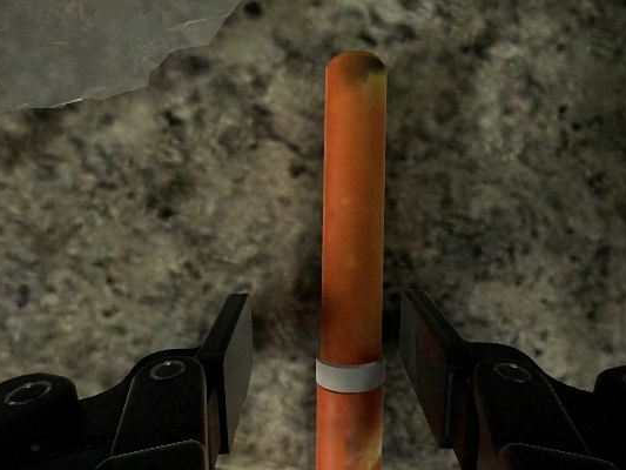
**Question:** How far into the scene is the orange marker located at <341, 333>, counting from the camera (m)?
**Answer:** 0.093 m

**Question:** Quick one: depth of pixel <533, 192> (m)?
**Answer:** 0.116 m

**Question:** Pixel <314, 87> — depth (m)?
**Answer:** 0.110 m

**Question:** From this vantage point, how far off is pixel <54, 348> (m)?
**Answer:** 0.106 m

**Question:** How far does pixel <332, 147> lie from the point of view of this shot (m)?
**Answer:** 0.094 m

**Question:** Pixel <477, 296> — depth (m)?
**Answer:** 0.115 m

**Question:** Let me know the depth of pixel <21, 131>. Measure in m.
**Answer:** 0.104 m

